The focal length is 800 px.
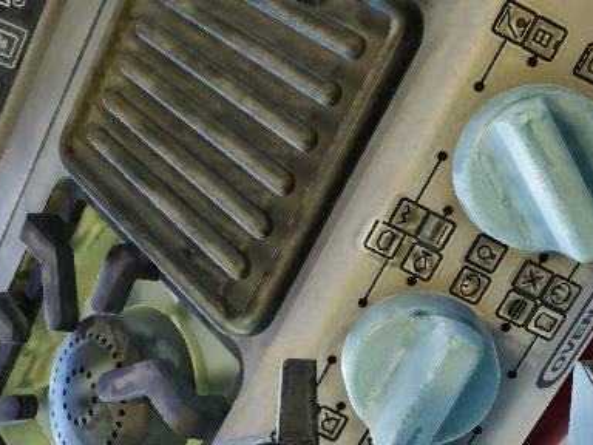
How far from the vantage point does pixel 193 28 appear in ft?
0.849

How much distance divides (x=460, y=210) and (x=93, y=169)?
14.1 centimetres

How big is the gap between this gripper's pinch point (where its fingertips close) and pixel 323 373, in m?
0.053

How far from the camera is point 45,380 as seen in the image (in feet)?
1.123

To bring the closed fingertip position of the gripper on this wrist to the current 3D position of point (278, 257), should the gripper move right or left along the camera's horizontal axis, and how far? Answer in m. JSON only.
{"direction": "left", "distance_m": 0.035}

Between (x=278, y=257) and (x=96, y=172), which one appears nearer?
(x=278, y=257)

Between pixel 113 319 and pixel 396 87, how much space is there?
0.449ft

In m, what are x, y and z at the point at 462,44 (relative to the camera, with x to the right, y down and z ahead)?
(0.041, -0.044, 0.196)

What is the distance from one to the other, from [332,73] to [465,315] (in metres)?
0.074

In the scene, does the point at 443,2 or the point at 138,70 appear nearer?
the point at 443,2

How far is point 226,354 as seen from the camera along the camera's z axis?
0.277 meters

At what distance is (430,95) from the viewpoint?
20.0 cm

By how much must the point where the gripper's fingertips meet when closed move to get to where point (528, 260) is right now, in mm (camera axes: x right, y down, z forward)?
(30, -27, 38)

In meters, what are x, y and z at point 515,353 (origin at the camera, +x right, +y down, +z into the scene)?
(0.058, 0.035, 0.213)

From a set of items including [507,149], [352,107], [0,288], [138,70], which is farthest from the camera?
[0,288]

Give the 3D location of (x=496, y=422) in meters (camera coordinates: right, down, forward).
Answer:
(0.055, 0.055, 0.219)

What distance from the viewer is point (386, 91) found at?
0.204m

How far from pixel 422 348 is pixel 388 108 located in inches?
2.44

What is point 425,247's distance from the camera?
20.6 centimetres

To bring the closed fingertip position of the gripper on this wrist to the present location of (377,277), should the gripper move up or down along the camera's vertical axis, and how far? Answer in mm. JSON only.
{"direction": "up", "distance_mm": 23}

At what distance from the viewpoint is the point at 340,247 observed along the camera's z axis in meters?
0.212

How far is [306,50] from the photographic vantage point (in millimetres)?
225

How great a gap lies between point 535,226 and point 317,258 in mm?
58

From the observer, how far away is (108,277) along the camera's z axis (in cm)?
25.9

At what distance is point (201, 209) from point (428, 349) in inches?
3.43

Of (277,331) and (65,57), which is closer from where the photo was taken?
(277,331)

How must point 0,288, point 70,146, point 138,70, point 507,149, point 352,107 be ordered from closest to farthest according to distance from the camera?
point 507,149, point 352,107, point 138,70, point 70,146, point 0,288
